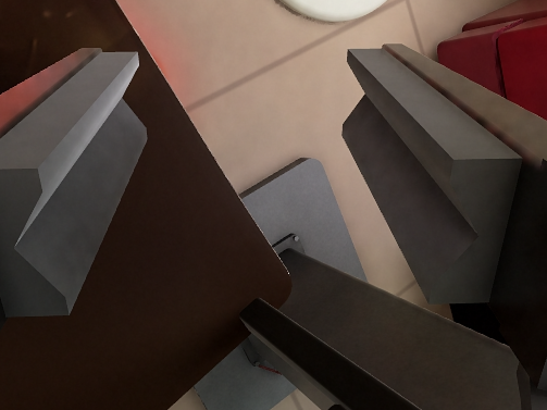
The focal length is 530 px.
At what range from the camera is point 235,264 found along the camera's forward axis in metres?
0.531

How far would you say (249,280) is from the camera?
54.1cm

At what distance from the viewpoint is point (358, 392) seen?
382mm

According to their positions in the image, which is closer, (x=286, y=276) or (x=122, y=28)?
(x=122, y=28)

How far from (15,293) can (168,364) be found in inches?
18.91

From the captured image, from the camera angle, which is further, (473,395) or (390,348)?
(390,348)

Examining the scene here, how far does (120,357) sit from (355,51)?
0.447 metres

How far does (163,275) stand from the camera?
0.496 meters

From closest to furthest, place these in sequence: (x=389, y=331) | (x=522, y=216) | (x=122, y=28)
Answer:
1. (x=522, y=216)
2. (x=122, y=28)
3. (x=389, y=331)

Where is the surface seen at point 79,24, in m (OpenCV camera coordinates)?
(-0.159, -0.148, 0.426)

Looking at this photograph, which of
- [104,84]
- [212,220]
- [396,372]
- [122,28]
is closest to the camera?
[104,84]

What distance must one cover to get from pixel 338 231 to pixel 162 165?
649 mm

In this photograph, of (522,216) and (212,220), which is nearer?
(522,216)

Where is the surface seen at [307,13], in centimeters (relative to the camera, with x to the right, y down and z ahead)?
(6.3, -35.8, 98.1)

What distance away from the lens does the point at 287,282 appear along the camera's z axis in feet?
1.851

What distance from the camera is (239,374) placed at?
3.339ft

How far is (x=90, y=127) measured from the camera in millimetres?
73

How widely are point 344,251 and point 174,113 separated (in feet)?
2.245

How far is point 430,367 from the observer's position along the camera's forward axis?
0.608m

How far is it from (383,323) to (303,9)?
590mm

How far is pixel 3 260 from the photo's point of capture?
5.9 cm

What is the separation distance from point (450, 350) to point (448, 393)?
0.064 m

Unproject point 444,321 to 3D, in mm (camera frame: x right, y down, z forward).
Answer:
(214, 146, 667)
